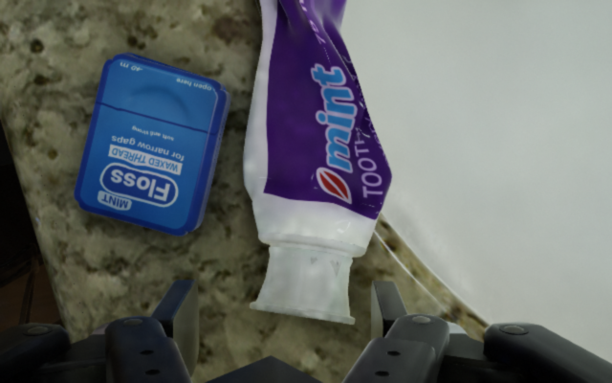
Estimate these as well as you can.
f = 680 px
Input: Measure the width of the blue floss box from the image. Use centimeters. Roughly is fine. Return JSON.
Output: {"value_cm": 4}
